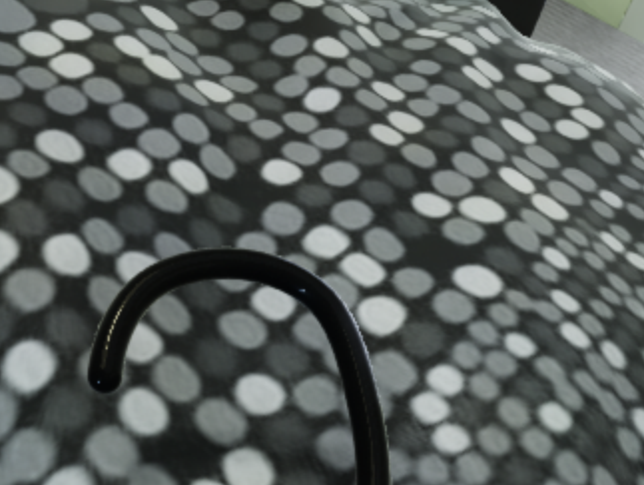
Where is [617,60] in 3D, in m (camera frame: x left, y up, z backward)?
(-0.545, 0.333, -1.878)

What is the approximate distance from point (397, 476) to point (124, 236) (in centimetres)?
9.5

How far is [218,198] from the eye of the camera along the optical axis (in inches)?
11.00

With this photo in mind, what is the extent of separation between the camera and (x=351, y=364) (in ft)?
0.633

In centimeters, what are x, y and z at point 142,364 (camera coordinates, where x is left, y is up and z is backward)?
(4.2, -2.8, -22.4)

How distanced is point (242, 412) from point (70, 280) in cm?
5.3

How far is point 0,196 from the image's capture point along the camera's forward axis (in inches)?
9.63

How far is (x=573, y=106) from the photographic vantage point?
36.8cm

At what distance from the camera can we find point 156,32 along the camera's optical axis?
13.15 inches

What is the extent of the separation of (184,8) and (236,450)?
0.200 metres

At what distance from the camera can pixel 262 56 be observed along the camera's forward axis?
0.345 m

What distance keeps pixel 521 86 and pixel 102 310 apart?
202mm

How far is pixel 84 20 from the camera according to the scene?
31.9 centimetres

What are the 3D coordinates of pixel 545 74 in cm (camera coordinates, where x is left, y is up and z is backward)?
(-8.4, 6.3, -38.2)

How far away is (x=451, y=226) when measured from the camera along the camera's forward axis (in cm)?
28.2

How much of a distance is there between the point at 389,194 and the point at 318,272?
4.0cm

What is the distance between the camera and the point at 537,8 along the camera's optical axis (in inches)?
31.08
